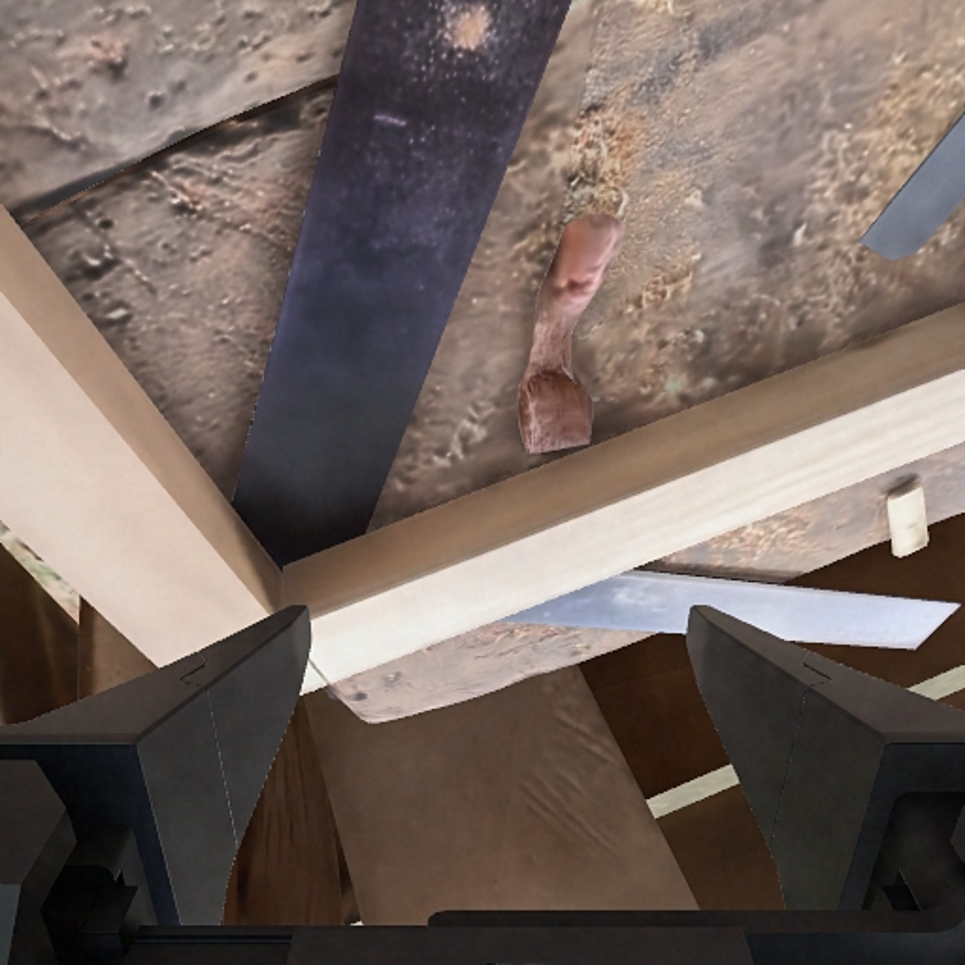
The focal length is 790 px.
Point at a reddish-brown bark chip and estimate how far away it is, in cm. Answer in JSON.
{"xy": [594, 249], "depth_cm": 23.0}
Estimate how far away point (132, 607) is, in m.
0.26
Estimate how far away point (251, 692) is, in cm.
14.6
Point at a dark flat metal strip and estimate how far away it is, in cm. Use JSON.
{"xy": [313, 492], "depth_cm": 28.5}
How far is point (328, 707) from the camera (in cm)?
116.7
